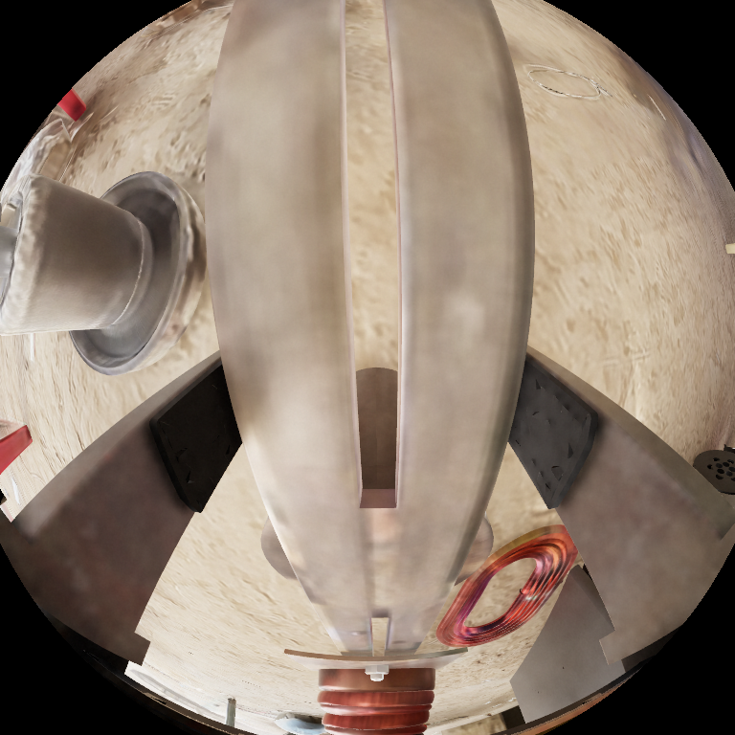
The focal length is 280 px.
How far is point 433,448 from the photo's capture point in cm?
6.7

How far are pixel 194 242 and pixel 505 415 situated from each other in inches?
10.01

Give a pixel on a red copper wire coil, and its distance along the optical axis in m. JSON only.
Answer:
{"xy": [546, 575], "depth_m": 0.284}

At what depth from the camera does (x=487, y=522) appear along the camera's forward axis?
9.1 cm

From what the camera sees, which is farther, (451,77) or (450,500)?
(450,500)

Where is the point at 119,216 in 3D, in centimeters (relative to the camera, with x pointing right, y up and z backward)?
(-20.4, 12.4, -14.2)

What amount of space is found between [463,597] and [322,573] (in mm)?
335

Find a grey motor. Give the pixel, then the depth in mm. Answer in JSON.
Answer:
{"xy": [114, 257], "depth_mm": 142}

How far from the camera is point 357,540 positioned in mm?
82

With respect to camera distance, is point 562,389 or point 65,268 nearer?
point 562,389

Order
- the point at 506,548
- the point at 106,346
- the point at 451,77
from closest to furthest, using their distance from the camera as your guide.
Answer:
the point at 451,77 → the point at 106,346 → the point at 506,548

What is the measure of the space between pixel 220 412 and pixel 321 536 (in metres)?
0.05

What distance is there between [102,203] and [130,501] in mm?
249

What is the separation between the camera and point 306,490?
0.07 meters

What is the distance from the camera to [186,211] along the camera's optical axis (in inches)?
7.08

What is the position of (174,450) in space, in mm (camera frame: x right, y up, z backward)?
(-36, -16, -42)

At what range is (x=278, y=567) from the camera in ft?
0.35

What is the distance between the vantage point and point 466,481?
72 millimetres

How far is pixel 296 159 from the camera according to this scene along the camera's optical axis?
43 millimetres
